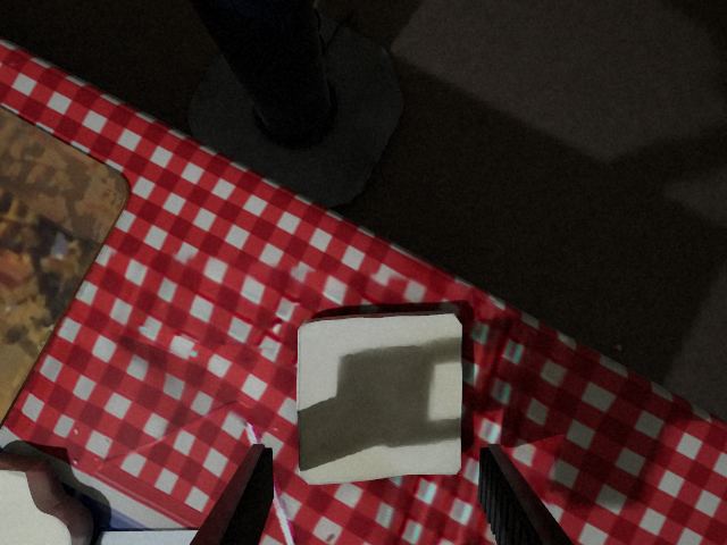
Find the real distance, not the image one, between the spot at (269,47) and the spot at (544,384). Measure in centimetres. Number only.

59.2

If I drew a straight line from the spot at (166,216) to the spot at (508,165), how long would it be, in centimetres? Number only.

93.1

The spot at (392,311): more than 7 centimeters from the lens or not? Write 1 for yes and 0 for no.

1

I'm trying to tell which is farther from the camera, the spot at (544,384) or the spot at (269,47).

spot at (269,47)

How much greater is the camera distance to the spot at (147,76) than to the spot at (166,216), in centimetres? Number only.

76.9

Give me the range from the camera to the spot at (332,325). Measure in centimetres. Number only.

13.9

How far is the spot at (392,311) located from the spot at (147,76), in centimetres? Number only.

111.1

